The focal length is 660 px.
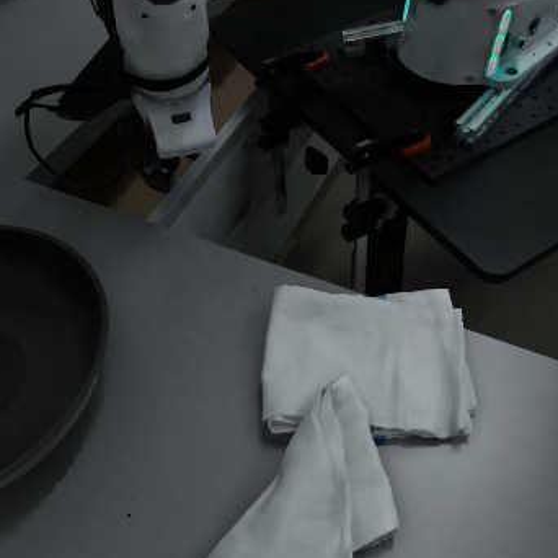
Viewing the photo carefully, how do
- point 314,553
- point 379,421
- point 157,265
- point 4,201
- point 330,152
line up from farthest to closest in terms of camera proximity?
point 330,152
point 4,201
point 157,265
point 379,421
point 314,553

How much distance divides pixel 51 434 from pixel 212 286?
0.234 m

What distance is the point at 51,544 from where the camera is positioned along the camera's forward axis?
54.2 centimetres

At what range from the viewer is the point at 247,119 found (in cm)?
96.3

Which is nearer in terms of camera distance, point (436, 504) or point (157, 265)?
point (436, 504)

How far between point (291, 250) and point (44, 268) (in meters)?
1.300

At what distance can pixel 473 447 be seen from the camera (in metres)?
0.569

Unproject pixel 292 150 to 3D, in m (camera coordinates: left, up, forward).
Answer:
(-0.025, 0.222, 1.158)

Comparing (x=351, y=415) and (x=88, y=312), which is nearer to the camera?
(x=351, y=415)

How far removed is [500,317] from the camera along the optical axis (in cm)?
176.9

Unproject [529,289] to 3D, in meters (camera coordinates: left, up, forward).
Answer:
(-0.700, -0.030, 1.822)

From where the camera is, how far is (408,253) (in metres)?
1.935

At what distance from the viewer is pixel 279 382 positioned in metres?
0.594

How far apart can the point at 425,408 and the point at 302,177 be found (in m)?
1.302

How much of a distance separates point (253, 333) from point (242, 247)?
94.0cm

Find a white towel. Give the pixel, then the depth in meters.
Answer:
(413, 348), 0.621 meters

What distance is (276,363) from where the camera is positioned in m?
0.610

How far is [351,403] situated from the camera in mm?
567
